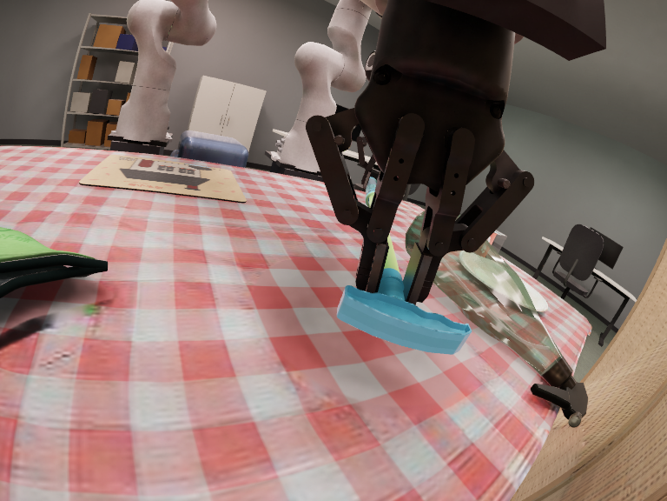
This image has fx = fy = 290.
**Question:** Judging by depth only, is the spot at pixel [349, 313] nearer to the viewer than the green spray bottle located at [505, 303]?
**Answer:** Yep.

**Question:** How do the spot at pixel [572, 396] and the spot at pixel [128, 21] compare, which is closer to the camera?
**Answer:** The spot at pixel [572, 396] is the nearer one.

**Question:** How far back from the lens is the spot at pixel [337, 171]?
**Answer:** Looks like 0.142 m.

**Question:** What's the z-distance of the spot at pixel [394, 57] from the camera?
**Answer:** The camera is 0.108 m from the spot at pixel [394, 57].

**Question:** Report the depth value at the spot at pixel [604, 395].
**Answer:** 0.577 m.

